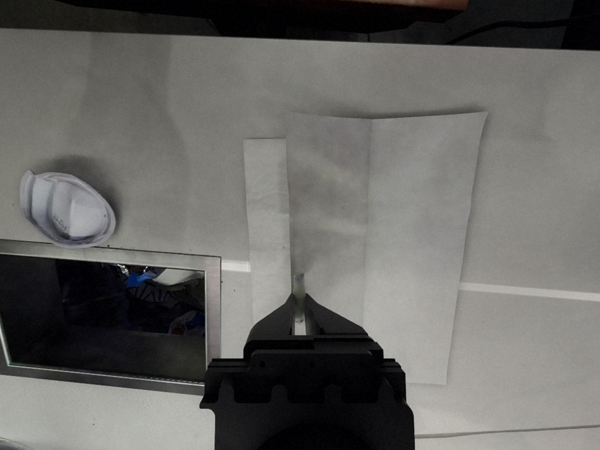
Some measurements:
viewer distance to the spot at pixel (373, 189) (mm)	227
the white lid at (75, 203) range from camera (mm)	219
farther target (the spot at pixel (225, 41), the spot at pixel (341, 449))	spot at pixel (225, 41)
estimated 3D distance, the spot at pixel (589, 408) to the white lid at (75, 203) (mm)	596
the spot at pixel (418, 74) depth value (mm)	205
